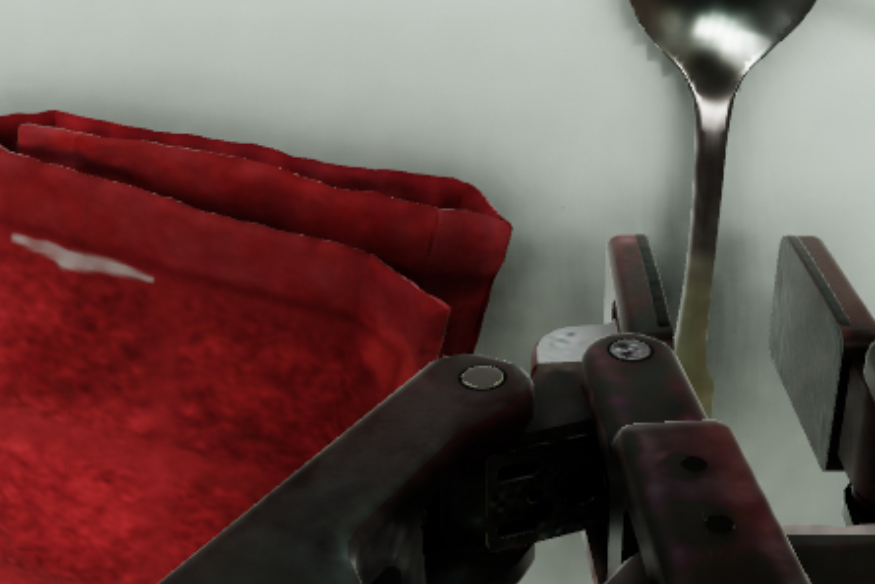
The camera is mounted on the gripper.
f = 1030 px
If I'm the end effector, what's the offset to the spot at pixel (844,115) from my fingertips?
2.5 centimetres to the right, then 2.5 centimetres up, then 1.8 centimetres forward.

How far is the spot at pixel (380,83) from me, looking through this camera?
17.2 centimetres.

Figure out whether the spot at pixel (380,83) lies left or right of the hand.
Left.

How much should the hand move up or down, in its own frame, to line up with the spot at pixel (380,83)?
3.1 centimetres up.

